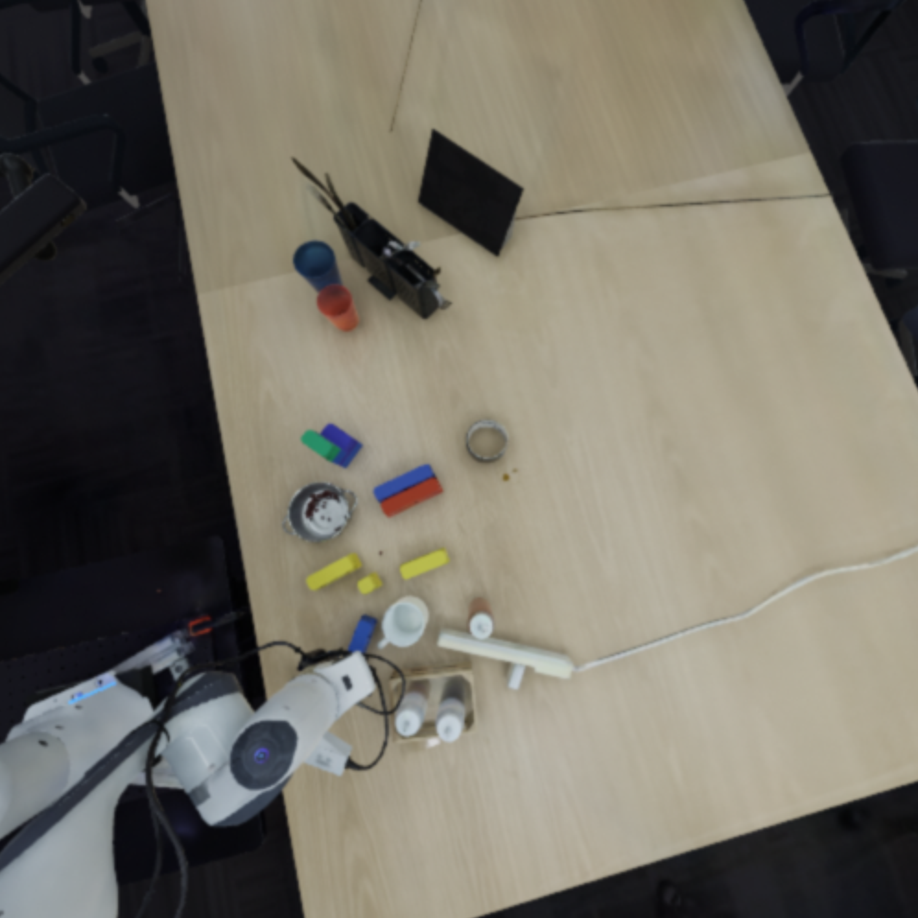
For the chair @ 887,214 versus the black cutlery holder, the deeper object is the chair.
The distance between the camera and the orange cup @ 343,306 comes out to nine hundred thirty-five millimetres.
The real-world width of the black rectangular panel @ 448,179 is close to one hundred fifty millimetres.
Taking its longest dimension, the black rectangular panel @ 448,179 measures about two hundred thirty-nine millimetres.
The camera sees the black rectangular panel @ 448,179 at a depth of nine hundred fourteen millimetres.
